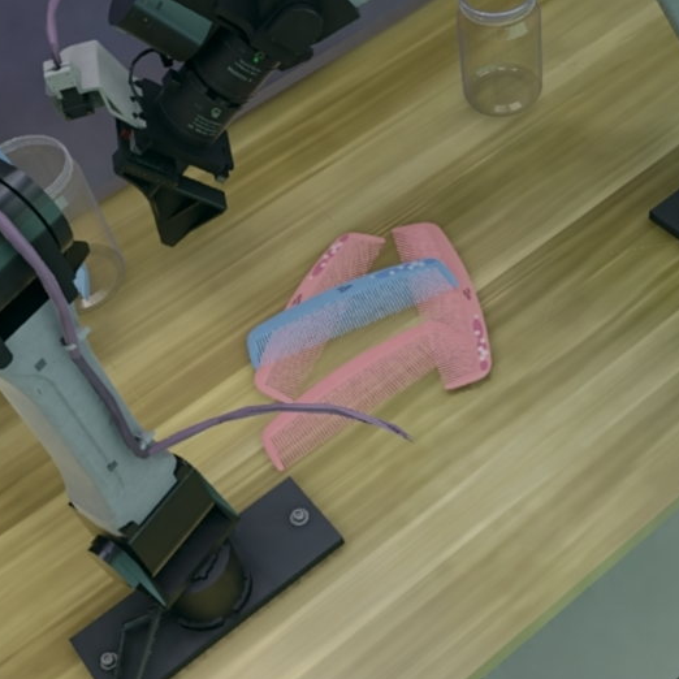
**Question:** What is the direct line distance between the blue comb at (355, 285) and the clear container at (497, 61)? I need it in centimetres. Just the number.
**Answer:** 26.6

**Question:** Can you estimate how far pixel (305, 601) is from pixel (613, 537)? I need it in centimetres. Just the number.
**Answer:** 24.1

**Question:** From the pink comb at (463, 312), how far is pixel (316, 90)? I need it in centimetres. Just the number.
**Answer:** 35.6

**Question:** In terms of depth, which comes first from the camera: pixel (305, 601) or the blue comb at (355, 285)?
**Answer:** pixel (305, 601)

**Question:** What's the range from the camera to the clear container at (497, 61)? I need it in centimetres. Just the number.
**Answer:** 107.9

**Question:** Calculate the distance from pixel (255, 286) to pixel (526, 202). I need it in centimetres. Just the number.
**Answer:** 27.2

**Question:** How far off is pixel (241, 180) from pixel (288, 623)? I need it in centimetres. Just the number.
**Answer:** 48.2

